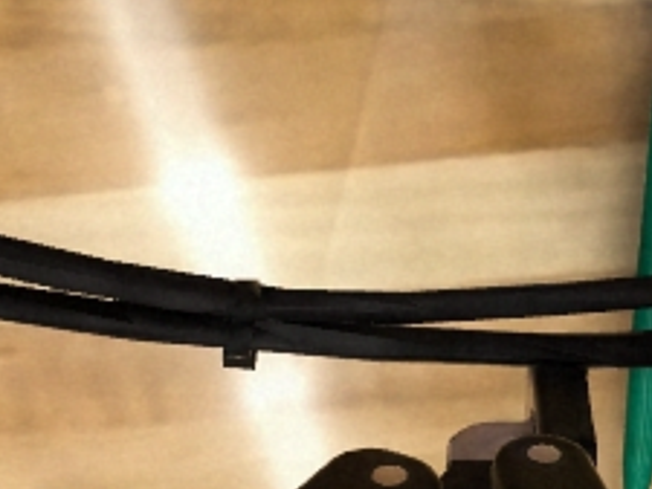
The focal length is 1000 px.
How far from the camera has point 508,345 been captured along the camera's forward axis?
0.472 ft

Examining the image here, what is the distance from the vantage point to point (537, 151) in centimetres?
19.9

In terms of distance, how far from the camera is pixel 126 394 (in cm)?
22.6

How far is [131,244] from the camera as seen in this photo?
8.60 inches

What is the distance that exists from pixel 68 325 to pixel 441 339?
0.053 m

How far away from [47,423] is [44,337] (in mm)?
20

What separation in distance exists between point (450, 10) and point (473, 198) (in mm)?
37

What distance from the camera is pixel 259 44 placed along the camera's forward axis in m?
0.205

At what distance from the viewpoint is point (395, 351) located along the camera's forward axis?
147mm

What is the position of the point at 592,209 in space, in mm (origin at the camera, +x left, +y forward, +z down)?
(-54, 199, -7)

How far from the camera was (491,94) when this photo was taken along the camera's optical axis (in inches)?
7.80

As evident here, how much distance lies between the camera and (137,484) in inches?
9.07

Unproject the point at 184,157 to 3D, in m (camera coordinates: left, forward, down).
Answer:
(0.028, 0.212, -0.017)

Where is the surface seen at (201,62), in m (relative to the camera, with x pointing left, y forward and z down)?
(0.024, 0.208, -0.036)

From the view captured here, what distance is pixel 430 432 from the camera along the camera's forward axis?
0.707 feet

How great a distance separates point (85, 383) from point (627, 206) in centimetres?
12.3
